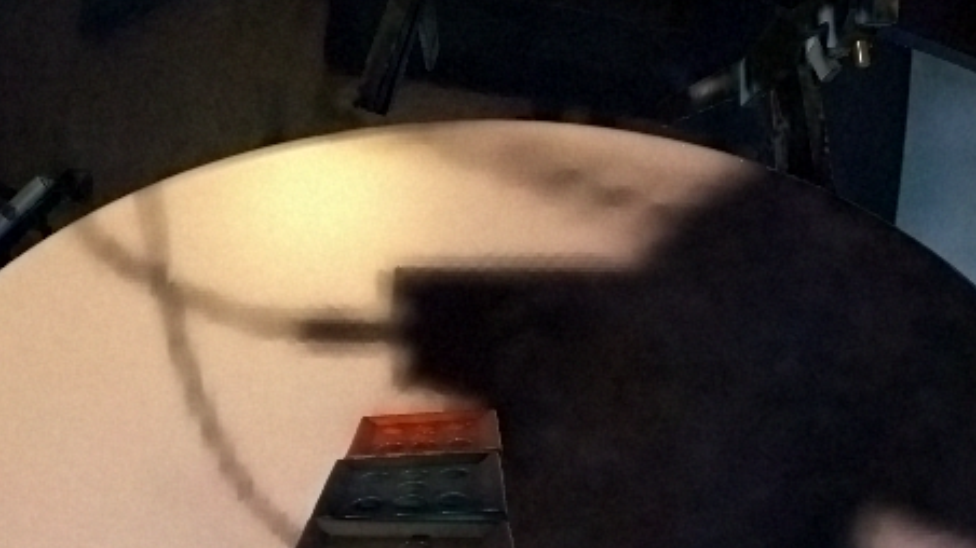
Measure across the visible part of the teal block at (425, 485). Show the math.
True size ≈ 5.4 cm
Endpoints: (324, 484), (502, 486)
Size in pixels = √((502 − 324)² + (486 − 484)²) = 178 px
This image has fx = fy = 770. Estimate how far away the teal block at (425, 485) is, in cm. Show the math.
Distance = focal length × true size / size in pixels = 770 × 5.4 / 178 = 23.4 cm
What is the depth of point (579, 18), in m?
1.270
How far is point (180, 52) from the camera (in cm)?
128.5
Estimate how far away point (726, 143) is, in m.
1.312
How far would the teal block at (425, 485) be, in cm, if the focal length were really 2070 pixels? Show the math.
Distance = focal length × true size / size in pixels = 2070 × 5.4 / 178 = 62.8 cm
